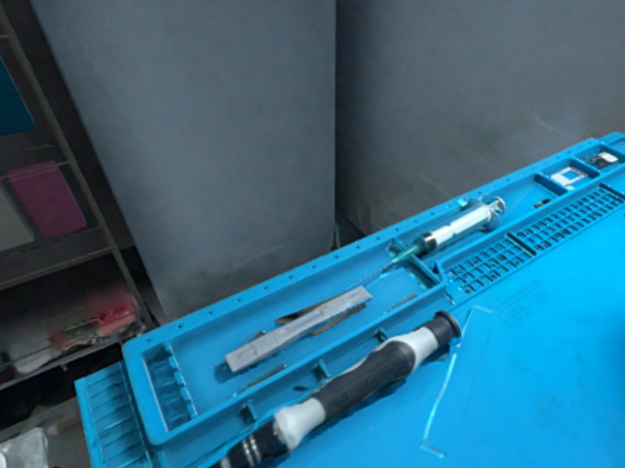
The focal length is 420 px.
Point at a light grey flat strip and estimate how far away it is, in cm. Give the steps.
Pixel: (335, 309)
Opposite edges: (229, 365), (368, 292)
Span in pixels = sqrt((368 - 229)^2 + (365 - 292)^2) = 157 px
Physical span: about 7.9 cm
Depth = focal length * physical span / span in pixels = 420 * 7.9 / 157 = 21.1 cm
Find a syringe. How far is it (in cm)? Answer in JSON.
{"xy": [487, 219], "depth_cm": 27.8}
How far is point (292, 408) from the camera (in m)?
0.170
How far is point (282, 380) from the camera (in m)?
0.193
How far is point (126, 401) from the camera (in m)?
0.187
